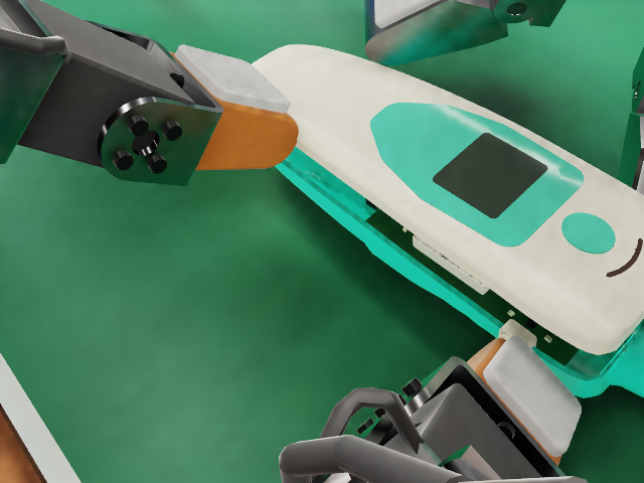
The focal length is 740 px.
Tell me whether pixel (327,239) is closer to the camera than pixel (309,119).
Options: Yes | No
No
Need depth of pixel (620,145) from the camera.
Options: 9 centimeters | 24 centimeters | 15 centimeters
24 centimeters
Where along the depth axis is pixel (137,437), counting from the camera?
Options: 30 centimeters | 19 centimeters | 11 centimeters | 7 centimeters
19 centimeters
